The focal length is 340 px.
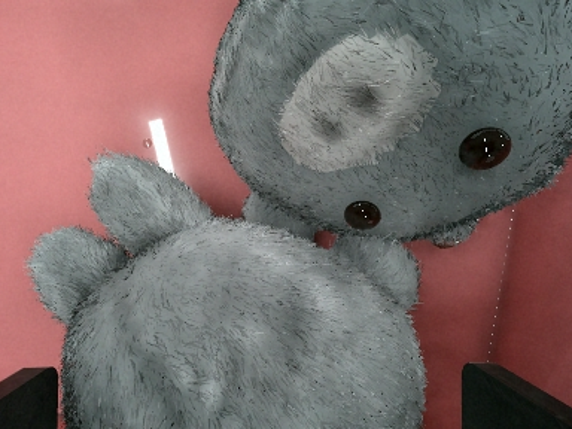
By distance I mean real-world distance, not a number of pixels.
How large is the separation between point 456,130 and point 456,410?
0.119 m

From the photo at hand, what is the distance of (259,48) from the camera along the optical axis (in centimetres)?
7.8

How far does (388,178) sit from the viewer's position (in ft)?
0.274

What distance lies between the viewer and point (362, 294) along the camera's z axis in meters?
0.083

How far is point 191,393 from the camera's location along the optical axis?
0.060 meters

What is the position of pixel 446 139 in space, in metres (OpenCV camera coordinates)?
(0.033, -0.016, 0.074)

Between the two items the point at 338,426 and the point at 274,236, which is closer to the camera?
the point at 338,426

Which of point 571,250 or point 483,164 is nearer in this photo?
point 483,164

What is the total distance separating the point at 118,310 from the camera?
0.071 m

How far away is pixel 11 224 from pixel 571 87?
6.90 inches

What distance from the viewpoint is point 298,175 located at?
0.088 metres

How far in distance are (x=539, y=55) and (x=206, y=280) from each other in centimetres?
7.5

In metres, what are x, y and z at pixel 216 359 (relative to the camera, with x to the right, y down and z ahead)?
(-0.013, 0.027, 0.063)

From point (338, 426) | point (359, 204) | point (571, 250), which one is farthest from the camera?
point (571, 250)

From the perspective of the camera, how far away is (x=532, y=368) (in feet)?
0.404

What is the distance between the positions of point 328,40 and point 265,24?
16mm

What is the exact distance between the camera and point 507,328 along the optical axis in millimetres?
136
